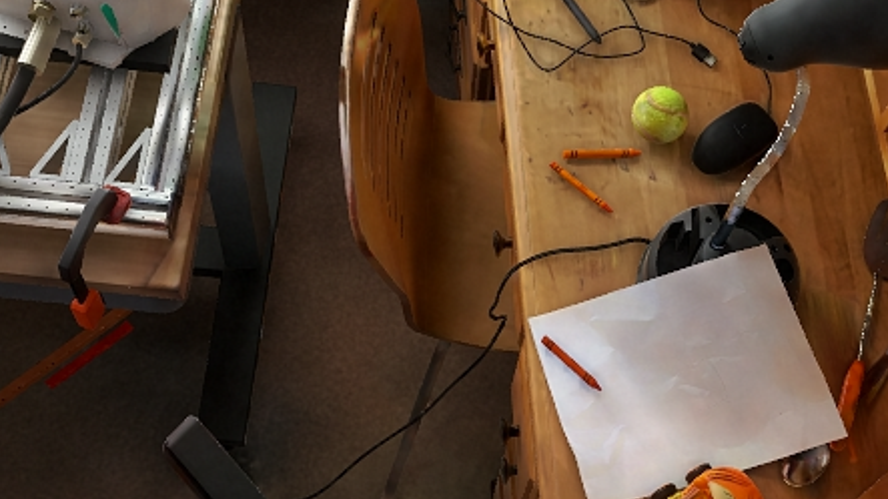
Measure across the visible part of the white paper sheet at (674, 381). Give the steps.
Actual size ≈ 26.3 cm
Endpoints: (559, 419), (807, 339)
Apparent size = √((807 - 559)² + (419 - 339)²) = 261 px
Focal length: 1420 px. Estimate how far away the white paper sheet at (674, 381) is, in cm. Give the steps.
Depth = focal length · actual size / apparent size = 1420 · 26.3 / 261 = 143.1 cm
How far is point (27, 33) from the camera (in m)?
1.478
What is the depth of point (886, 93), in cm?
146.6
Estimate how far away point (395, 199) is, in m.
1.705
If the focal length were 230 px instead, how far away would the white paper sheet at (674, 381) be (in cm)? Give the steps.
Depth = focal length · actual size / apparent size = 230 · 26.3 / 261 = 23.2 cm
